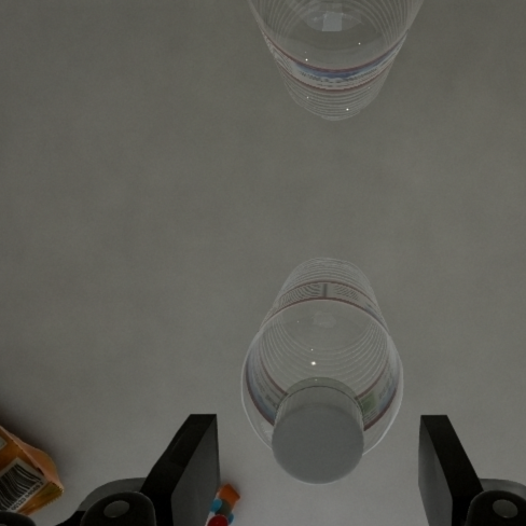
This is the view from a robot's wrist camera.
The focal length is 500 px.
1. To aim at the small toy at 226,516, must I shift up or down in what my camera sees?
To face the small toy at 226,516 head-on, the arm should shift in its camera frame down.
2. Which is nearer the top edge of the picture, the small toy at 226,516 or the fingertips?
The fingertips are closer to the top edge than the small toy at 226,516.
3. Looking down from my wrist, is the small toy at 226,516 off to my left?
yes
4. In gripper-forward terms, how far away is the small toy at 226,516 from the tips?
Depth-wise, along the approach, the small toy at 226,516 lies in front of the fingers by 176 mm.
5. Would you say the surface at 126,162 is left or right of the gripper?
In this image, the surface at 126,162 sits on the gripper's left.
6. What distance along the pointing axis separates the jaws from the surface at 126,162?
Projected onto the approach axis, the distance from the fingertips to the surface at 126,162 comes to 206 mm.
